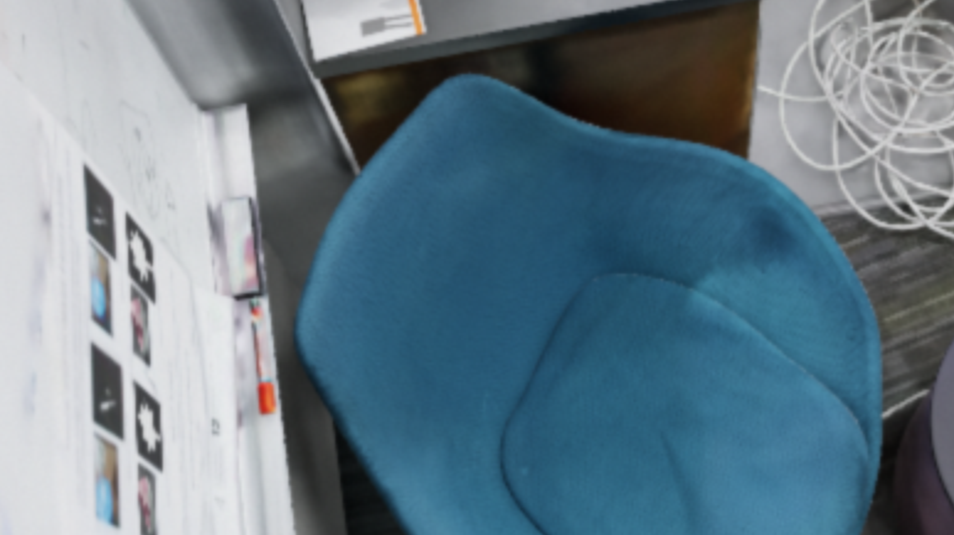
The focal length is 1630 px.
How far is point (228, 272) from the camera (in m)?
2.01
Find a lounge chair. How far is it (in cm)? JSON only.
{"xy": [676, 299], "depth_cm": 242.3}
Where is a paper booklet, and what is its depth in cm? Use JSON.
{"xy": [378, 16], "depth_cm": 206.5}
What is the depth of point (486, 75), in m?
2.18
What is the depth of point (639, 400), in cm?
239.3
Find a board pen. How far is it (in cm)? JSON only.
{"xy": [257, 306], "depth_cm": 198.7}
